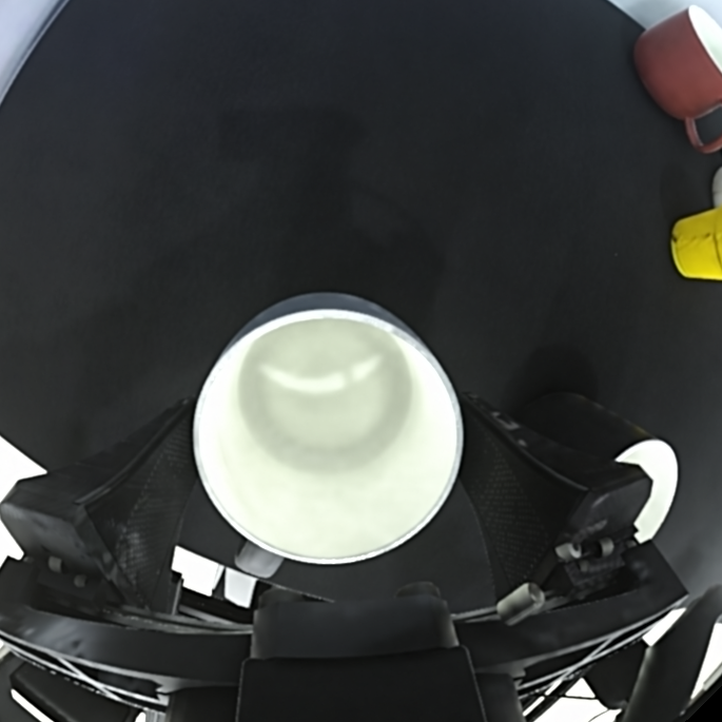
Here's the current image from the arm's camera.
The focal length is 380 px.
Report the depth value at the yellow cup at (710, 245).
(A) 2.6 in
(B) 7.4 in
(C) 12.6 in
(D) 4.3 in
(B) 7.4 in

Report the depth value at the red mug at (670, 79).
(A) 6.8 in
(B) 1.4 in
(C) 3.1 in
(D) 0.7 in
(A) 6.8 in

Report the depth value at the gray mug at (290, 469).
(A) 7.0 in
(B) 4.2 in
(A) 7.0 in

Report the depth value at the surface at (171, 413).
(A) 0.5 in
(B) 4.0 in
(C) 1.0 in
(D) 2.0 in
(B) 4.0 in

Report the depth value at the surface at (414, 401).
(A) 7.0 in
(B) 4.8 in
(A) 7.0 in

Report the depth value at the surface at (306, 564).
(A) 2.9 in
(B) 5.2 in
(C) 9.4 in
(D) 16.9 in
(C) 9.4 in

